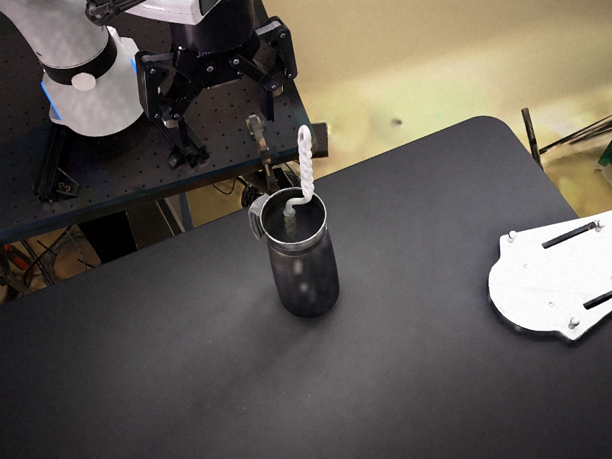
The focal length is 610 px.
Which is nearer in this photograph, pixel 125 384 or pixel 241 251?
pixel 125 384

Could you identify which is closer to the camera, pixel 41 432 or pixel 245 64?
pixel 245 64

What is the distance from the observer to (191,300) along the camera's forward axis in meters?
0.969

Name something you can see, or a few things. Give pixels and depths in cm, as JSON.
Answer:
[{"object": "metal mounting plate", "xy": [539, 297], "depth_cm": 89.6}, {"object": "white twisted utensil", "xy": [307, 153], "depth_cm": 70.5}]

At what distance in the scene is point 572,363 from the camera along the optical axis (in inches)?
34.03

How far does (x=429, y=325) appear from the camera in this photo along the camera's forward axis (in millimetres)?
913

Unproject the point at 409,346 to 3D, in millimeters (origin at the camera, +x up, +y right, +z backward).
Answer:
(-173, 153, -900)

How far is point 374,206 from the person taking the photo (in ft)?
3.360

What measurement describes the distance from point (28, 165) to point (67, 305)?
10.46 inches

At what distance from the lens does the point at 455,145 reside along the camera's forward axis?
3.517ft

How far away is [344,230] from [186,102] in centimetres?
48.2

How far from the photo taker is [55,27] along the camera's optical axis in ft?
2.785

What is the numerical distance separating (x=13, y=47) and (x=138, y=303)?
0.621 meters

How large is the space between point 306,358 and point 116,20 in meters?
0.795

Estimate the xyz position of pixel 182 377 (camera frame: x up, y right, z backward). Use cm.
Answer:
(-21.9, -18.2, -90.8)

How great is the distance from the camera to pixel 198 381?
903 mm

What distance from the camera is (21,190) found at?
3.420ft

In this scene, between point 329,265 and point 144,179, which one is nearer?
point 329,265
